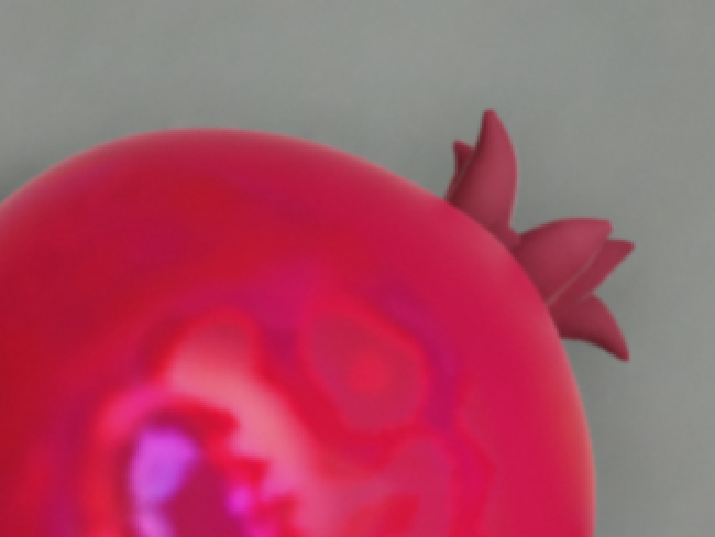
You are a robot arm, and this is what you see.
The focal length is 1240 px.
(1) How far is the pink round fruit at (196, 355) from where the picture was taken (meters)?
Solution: 0.099
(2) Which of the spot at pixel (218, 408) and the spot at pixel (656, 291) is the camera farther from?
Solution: spot at pixel (656, 291)
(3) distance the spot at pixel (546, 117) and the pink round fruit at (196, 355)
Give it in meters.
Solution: 0.099
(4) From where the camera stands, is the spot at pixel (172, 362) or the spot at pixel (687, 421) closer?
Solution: spot at pixel (172, 362)
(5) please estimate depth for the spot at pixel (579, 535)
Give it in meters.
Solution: 0.113
